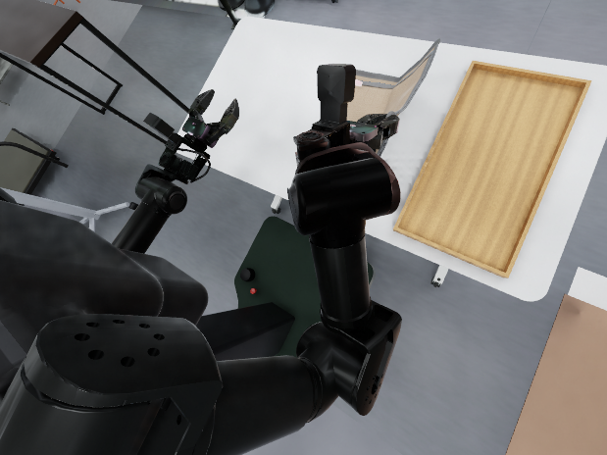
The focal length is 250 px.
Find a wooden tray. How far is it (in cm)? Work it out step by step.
Location: (517, 126)
Endpoints: (450, 249), (523, 77)
Size in the image = sqrt((523 - 450)^2 + (249 - 77)^2) = 187 px
True size: about 48.0 cm
Distance = focal length * true size / size in the image = 250 * 48.0 / 187 = 64.2 cm
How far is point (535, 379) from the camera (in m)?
1.099
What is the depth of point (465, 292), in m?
1.250
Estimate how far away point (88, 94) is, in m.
1.404
